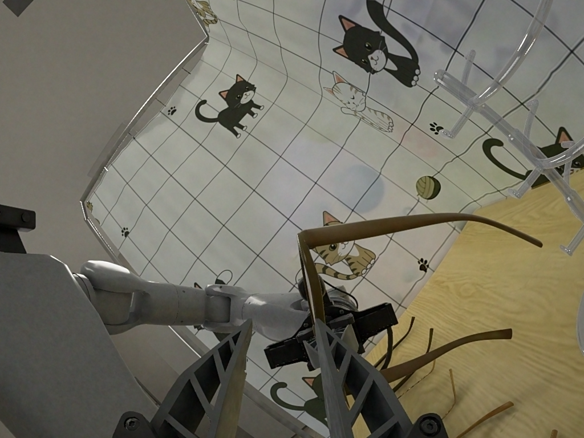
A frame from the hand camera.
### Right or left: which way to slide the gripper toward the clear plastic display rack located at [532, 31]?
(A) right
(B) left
(A)

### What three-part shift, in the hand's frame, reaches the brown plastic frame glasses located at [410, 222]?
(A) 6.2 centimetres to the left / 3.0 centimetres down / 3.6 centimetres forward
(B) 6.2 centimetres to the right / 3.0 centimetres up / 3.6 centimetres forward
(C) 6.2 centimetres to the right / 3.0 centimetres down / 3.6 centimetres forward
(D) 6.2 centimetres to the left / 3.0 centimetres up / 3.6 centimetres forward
(B)

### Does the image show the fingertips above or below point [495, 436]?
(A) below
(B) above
(B)

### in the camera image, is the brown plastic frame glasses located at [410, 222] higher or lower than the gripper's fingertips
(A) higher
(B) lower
(A)

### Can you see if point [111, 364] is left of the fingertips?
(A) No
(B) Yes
(B)

